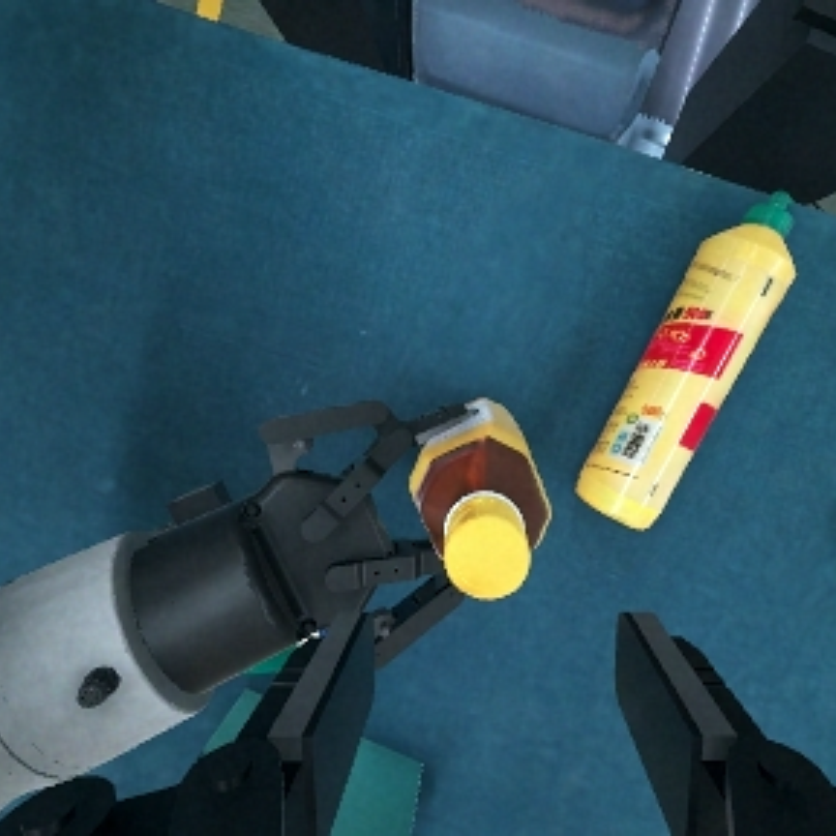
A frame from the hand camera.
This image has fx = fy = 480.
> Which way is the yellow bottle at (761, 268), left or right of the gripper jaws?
Right.
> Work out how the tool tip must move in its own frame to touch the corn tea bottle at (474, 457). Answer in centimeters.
0.6 cm to the left, 2.4 cm up, 9.2 cm forward.
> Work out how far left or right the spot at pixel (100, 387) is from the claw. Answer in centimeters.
28.7 cm to the left.
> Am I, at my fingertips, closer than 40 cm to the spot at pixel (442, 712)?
Yes.
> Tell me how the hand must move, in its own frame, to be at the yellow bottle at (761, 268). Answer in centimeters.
16.3 cm to the right, 11.5 cm up, 19.8 cm forward.
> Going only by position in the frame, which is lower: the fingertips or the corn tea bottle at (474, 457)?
The fingertips.
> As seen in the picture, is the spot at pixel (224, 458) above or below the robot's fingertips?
Above.
